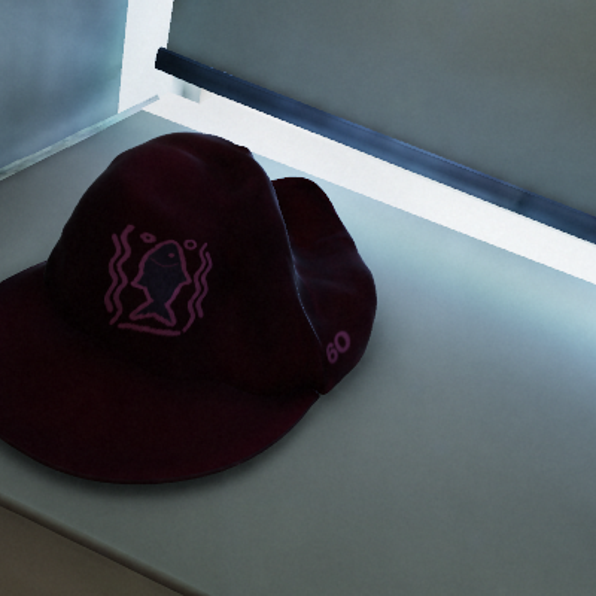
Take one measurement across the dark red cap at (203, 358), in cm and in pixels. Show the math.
Actual size ≈ 17.3 cm
Opposite edges: (67, 223), (282, 437)
Apparent size = √((282 − 67)² + (437 − 223)²) = 303 px
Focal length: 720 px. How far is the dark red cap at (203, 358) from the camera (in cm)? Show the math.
Distance from the camera = focal length × actual size / apparent size = 720 × 17.3 / 303 = 41.1 cm
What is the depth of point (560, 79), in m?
0.540
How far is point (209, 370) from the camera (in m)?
0.395
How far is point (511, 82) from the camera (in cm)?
55.2
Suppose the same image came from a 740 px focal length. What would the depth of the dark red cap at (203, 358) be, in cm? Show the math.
Distance from the camera = focal length × actual size / apparent size = 740 × 17.3 / 303 = 42.3 cm
